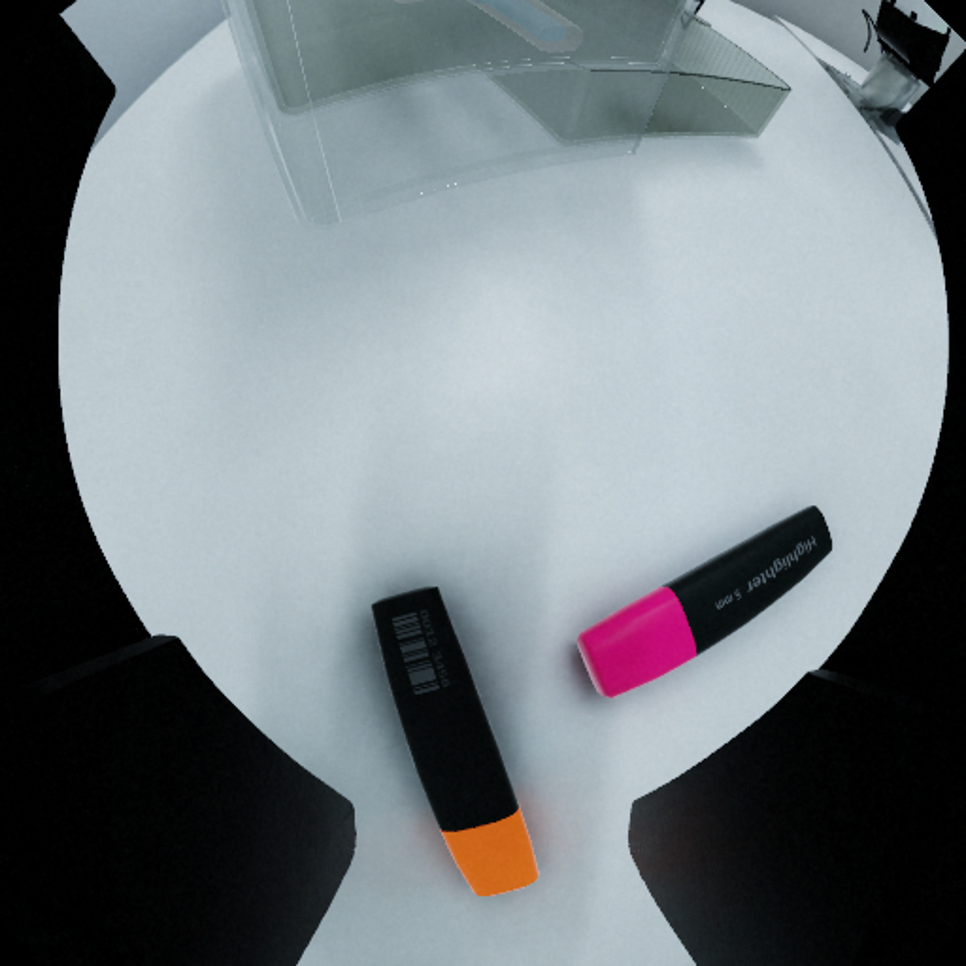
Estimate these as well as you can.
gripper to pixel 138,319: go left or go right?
left
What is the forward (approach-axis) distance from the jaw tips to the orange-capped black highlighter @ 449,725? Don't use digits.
thirty-seven millimetres
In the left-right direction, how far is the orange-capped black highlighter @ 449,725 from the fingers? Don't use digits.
left by twelve millimetres
